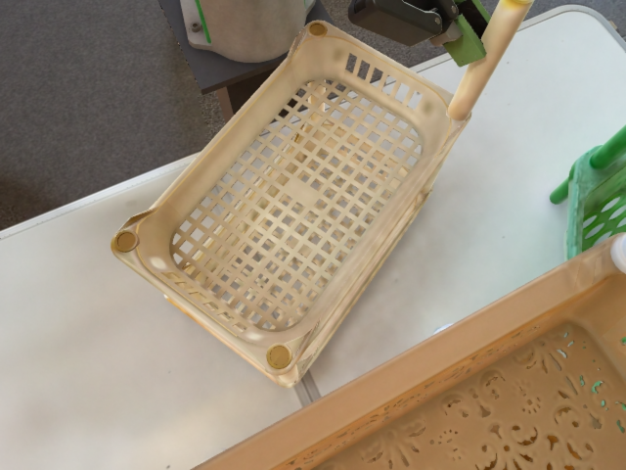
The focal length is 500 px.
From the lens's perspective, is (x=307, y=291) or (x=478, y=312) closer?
(x=478, y=312)

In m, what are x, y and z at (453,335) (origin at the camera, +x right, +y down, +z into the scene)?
(0.066, 0.047, 0.236)

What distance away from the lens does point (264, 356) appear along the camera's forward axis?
367 millimetres

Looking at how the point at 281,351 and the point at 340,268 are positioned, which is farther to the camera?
the point at 340,268

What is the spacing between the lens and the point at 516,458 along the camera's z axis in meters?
0.255

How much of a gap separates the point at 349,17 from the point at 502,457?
0.269 m

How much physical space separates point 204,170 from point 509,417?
1.015 feet

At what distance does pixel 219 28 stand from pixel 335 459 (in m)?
0.556

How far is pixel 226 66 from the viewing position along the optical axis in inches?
26.50

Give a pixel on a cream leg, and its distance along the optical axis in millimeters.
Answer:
[514,16], 323 millimeters

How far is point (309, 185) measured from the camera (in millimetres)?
457

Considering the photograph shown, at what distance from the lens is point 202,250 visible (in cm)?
43.5

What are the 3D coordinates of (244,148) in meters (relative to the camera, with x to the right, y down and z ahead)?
(-0.064, -0.081, 0.469)

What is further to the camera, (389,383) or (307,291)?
(307,291)

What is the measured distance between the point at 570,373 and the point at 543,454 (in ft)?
0.148

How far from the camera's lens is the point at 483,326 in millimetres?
238

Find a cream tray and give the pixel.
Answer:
[154,259]

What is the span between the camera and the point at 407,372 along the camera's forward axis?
230mm

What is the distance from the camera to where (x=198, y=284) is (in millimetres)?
425
